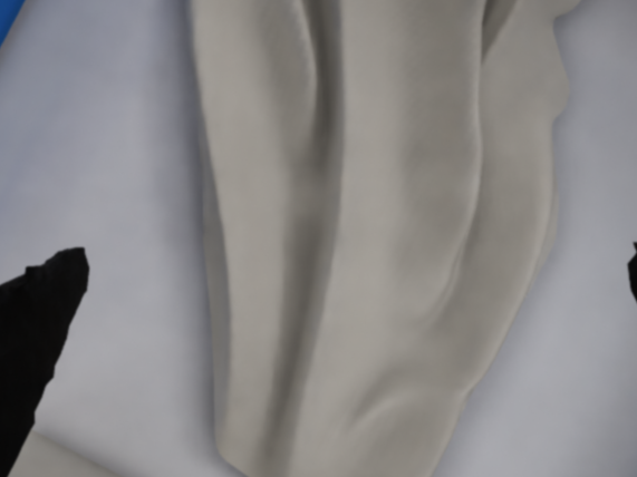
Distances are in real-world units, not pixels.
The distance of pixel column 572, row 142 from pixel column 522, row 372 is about 8cm.
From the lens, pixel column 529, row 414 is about 24cm away.
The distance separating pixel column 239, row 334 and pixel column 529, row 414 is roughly 10cm.
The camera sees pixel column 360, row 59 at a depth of 20cm.
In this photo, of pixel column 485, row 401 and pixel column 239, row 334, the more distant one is pixel column 485, row 401.
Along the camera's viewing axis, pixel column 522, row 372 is 24cm out.
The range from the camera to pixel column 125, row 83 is 23cm.
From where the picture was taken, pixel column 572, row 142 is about 23cm away.
